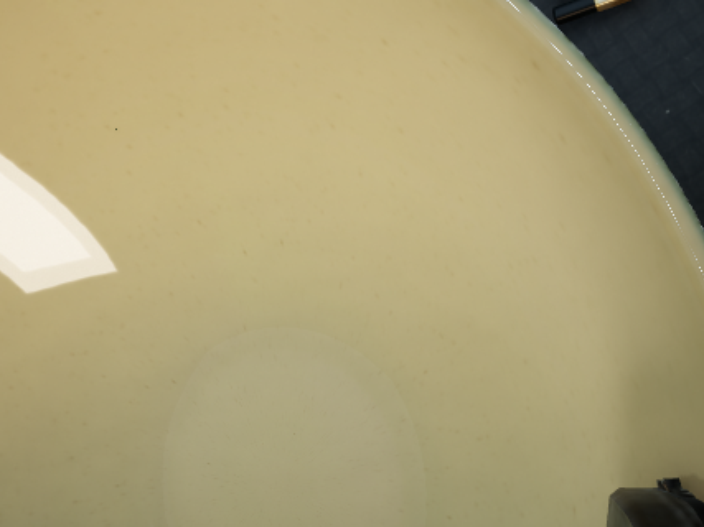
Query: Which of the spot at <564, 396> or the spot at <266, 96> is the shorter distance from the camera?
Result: the spot at <564, 396>
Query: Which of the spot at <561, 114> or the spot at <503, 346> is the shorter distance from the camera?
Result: the spot at <561, 114>
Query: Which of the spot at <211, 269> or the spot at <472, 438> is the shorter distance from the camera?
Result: the spot at <472, 438>
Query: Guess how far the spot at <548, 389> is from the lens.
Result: 6.0 inches
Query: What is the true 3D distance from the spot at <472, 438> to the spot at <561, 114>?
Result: 3.3 inches
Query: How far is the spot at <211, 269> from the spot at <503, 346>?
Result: 3.1 inches
